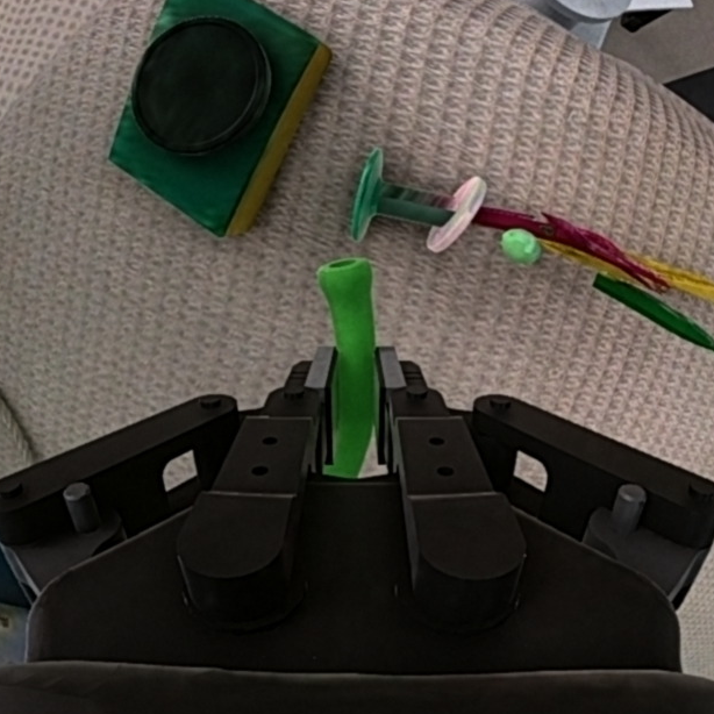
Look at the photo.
Depth-wise, along the approach, the colorful toy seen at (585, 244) lies in front of the fingers by 3 cm.
Judging by the wrist camera, the tool tip reaches alignment with the black round disc seen at (187, 112) by moving up.
The gripper is lined up with the colorful toy once it moves 9 cm right and 4 cm up.
Seen from the wrist camera, the black round disc seen at (187, 112) is offset from the fingertips by 7 cm left.
In the gripper's forward direction, the gap from the tips to the black round disc seen at (187, 112) measures 4 cm.
